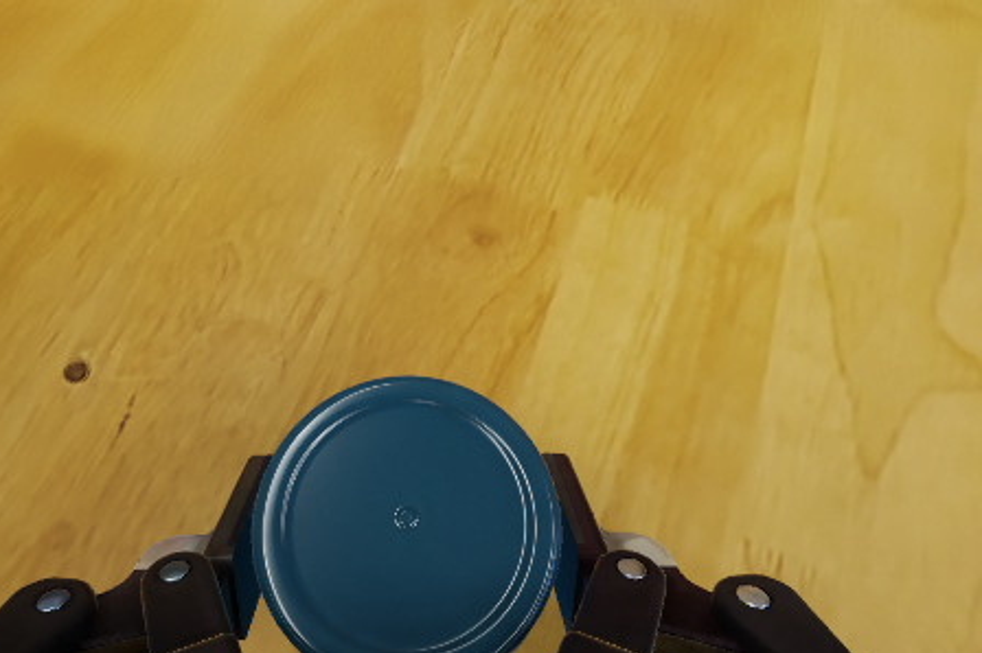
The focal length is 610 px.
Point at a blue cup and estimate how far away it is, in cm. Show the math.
Position in the image: (435, 570)
Edges: (252, 537), (560, 537)
Apparent size = 560 - 252 = 308 px
True size ≈ 5.3 cm
Distance = focal length · true size / apparent size = 610 · 5.3 / 308 = 10.5 cm
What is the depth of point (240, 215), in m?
0.236
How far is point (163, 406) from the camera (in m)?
0.204
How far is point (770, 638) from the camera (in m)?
0.091
